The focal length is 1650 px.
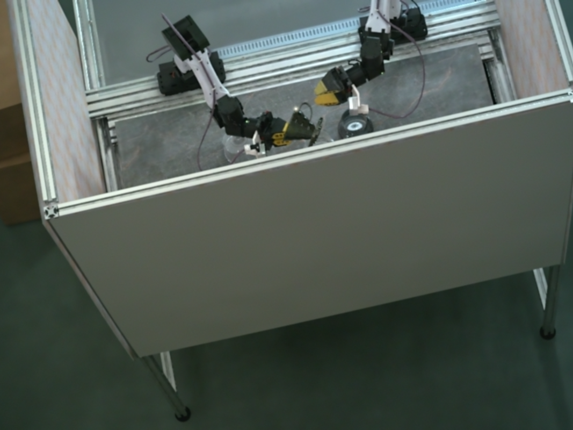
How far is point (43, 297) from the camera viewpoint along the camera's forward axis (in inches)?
217.88

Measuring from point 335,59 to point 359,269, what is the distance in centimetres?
81.1

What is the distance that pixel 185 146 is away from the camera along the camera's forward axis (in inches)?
189.73

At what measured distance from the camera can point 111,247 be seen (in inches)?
153.21

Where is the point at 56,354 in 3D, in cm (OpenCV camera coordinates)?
(-76.2, 46.1, 545.5)

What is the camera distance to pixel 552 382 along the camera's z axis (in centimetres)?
523.9

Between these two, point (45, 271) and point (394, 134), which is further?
point (45, 271)

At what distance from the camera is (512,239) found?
4.36m

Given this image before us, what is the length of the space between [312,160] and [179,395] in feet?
6.13

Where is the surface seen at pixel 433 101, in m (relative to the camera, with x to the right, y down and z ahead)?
(0.426, -0.330, 4.787)

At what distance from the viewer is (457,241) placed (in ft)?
14.06

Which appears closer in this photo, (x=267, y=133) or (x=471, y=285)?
(x=267, y=133)

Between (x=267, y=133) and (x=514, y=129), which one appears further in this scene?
(x=267, y=133)

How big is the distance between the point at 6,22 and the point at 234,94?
2.481 ft

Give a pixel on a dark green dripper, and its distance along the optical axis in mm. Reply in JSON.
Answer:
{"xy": [302, 126], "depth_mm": 4429}

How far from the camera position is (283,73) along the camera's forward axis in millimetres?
4876

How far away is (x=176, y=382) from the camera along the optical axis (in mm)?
5375

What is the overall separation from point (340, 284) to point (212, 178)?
2.753ft
